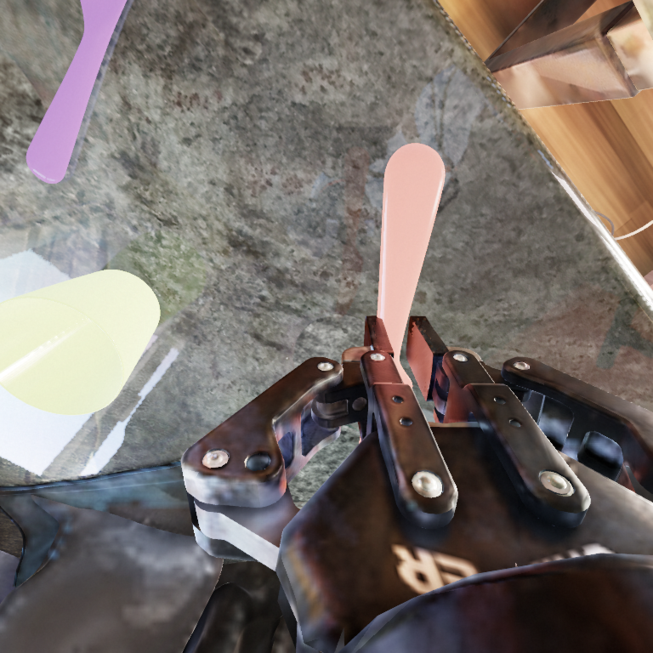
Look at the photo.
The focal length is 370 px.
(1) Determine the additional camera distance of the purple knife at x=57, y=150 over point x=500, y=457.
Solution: 14.5 cm
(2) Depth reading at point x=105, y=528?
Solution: 34.8 cm
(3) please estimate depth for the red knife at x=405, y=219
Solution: 14.3 cm
